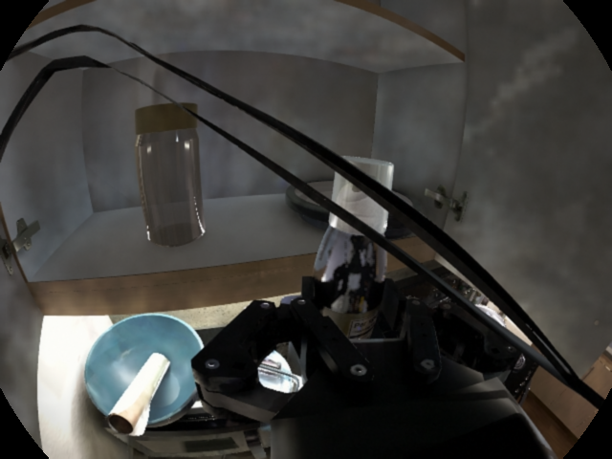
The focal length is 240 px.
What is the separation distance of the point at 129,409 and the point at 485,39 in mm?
876

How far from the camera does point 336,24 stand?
0.280 meters

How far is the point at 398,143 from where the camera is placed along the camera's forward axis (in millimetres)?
541

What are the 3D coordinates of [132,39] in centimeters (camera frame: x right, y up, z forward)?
(-30.7, 33.6, 24.1)

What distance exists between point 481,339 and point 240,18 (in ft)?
1.509

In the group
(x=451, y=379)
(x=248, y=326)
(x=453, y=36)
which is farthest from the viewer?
(x=453, y=36)

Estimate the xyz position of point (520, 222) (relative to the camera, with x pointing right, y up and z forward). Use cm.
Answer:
(34.3, 1.1, 26.9)

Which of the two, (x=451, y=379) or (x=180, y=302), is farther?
(x=180, y=302)

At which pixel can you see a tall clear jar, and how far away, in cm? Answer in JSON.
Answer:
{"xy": [177, 146], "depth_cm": 27.0}

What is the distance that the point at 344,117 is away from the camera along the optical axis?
0.577 metres

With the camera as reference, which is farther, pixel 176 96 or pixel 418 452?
pixel 176 96

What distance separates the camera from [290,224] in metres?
0.426

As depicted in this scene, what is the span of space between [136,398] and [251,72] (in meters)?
0.698

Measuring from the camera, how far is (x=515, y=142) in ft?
0.839

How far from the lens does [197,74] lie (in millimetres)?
407

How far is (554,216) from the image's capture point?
0.210 m

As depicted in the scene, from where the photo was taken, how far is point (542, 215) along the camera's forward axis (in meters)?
0.230

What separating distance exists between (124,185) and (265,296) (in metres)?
0.433
